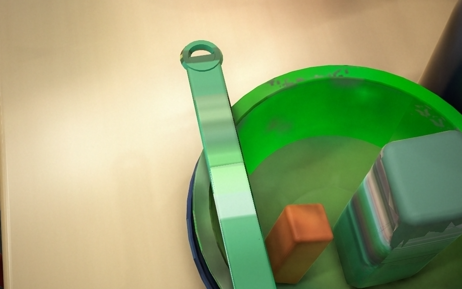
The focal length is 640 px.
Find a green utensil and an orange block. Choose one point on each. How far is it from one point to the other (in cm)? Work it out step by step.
Green utensil: pixel (233, 216), depth ≈ 27.3 cm
Orange block: pixel (305, 225), depth ≈ 27.3 cm
Offset across the image ≈ 3.1 cm
Depth offset = 27.3 - 27.3 = 0.0 cm
Total distance = √(offset across the image² + depth offset²) = √(3.1² + 0.0²) = 3.1 cm
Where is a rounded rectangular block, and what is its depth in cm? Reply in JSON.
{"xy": [374, 232], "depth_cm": 26.7}
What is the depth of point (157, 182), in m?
0.354
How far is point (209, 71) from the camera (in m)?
0.308
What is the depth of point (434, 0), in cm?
42.4
